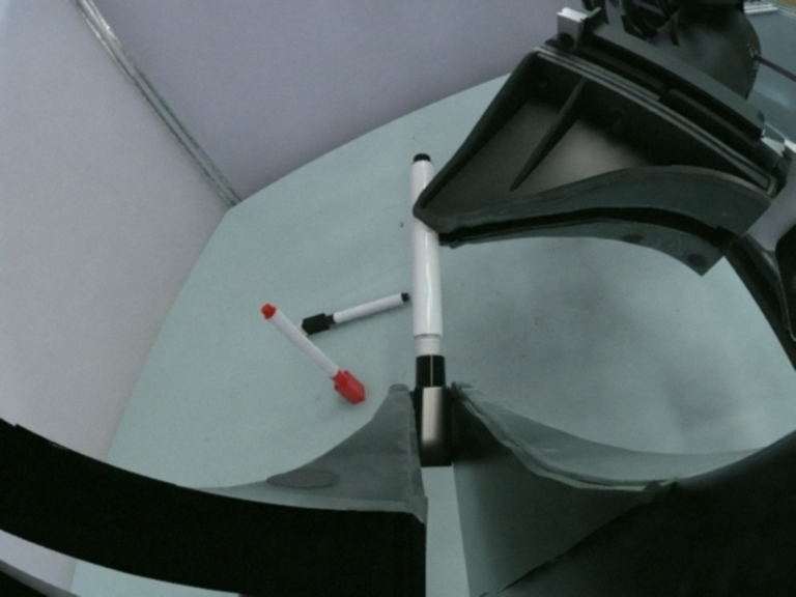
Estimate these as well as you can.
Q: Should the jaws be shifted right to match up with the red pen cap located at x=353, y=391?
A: no
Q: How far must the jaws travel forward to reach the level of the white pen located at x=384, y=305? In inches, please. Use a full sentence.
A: In the gripper's forward direction, the gap from the tips to the white pen located at x=384, y=305 measures 6.9 inches.
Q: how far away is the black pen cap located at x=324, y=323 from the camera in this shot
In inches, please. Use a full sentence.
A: The black pen cap located at x=324, y=323 sits 13.5 inches from the camera.
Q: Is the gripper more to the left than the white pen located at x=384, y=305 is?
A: no
